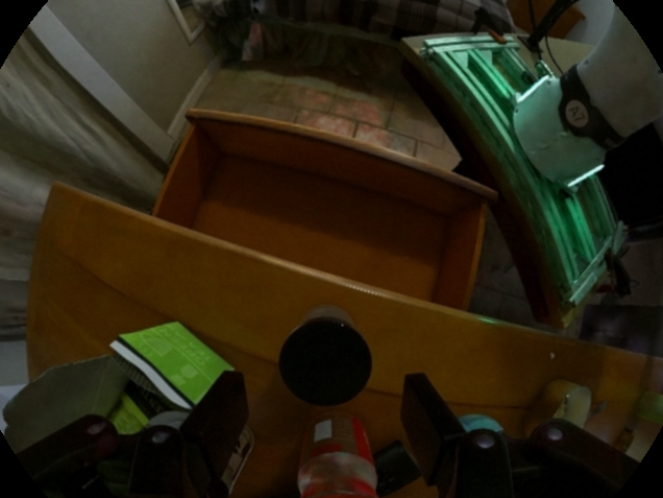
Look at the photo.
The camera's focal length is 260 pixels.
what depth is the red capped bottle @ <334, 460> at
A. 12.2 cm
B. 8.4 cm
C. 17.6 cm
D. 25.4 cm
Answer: A.
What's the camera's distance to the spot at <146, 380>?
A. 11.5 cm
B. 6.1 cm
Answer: A.
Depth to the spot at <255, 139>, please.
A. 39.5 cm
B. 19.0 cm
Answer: A.
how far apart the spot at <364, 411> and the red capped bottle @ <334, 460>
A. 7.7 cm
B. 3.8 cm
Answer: A.
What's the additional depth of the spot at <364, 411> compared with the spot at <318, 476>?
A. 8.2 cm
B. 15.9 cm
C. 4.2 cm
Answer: A.
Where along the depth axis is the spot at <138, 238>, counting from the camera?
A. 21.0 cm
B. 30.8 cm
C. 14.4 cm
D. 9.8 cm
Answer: A.
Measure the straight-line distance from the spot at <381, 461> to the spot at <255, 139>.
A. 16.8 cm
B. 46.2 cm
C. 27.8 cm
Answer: B.
